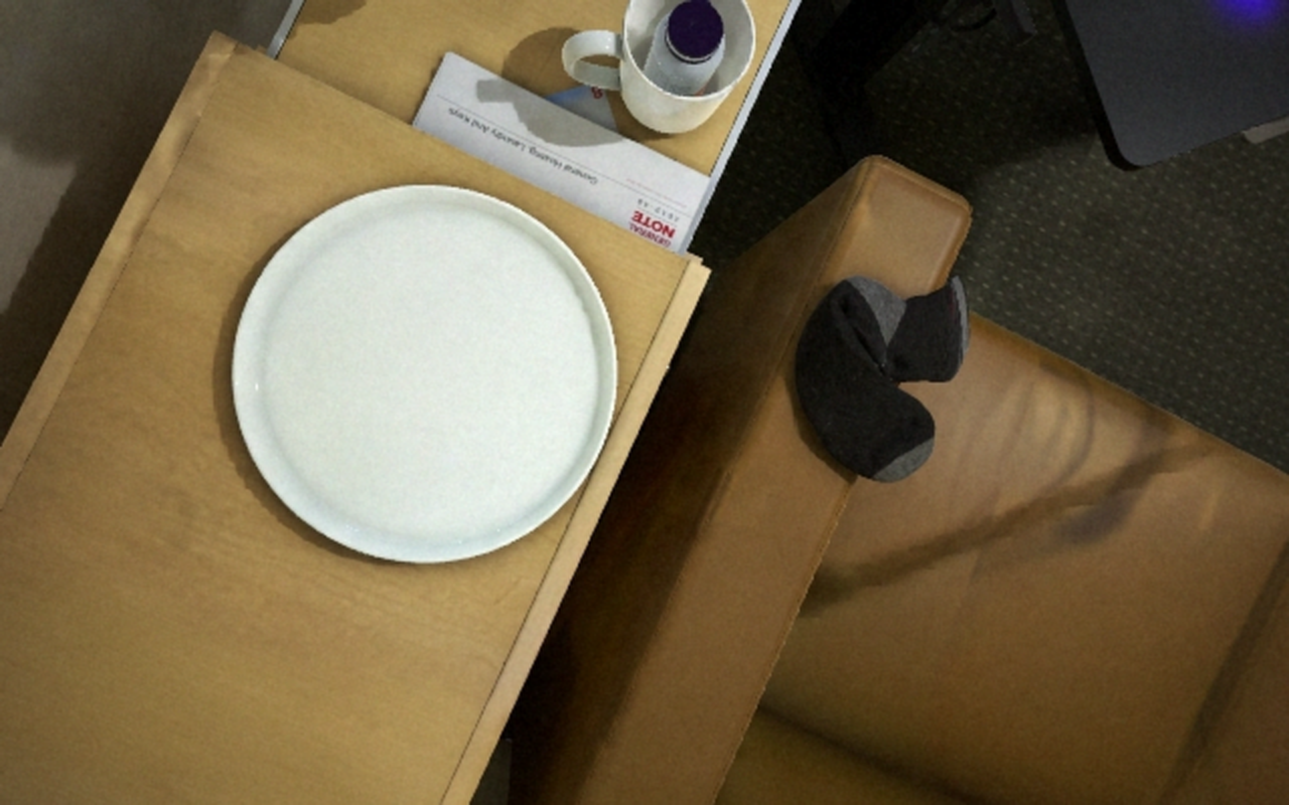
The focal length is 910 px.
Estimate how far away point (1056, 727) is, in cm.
100.6
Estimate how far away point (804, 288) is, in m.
0.734
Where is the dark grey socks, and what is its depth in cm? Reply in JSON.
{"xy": [838, 369], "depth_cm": 68.9}
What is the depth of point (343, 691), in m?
0.642
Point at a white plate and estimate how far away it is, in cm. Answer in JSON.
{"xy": [430, 447], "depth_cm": 64.7}
